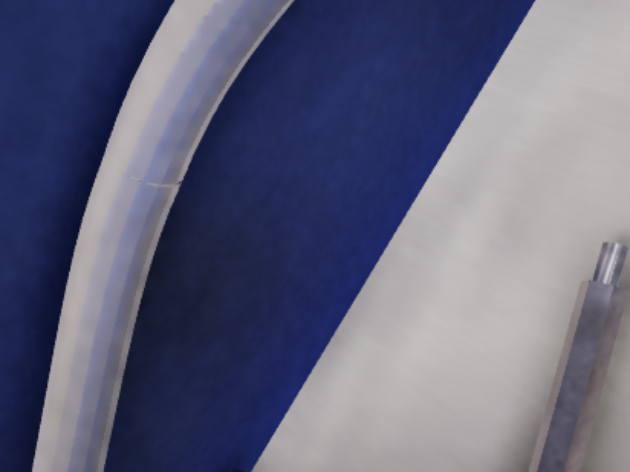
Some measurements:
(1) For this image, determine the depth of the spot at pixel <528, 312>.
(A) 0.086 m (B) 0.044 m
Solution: A
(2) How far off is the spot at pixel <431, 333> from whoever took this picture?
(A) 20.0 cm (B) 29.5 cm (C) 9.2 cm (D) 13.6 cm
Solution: C
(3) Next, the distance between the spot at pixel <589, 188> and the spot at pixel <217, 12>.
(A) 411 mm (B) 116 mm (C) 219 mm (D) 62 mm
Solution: D
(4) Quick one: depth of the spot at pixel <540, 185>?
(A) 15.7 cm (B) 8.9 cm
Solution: B
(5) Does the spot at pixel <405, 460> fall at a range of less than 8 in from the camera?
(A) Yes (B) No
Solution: A
